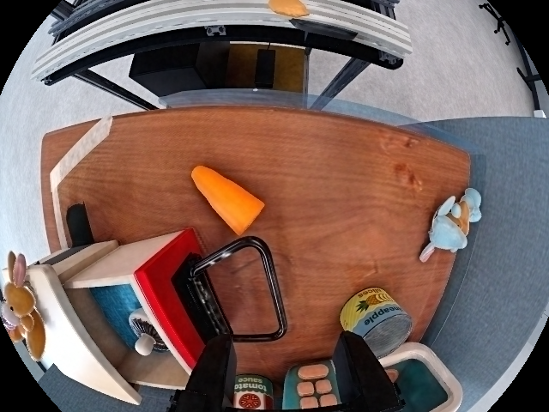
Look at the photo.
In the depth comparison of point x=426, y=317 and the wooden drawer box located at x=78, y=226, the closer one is the wooden drawer box located at x=78, y=226.
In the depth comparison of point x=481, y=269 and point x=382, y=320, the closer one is point x=382, y=320.
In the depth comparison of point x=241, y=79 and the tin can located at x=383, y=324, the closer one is the tin can located at x=383, y=324.
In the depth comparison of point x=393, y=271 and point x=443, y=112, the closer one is point x=393, y=271.
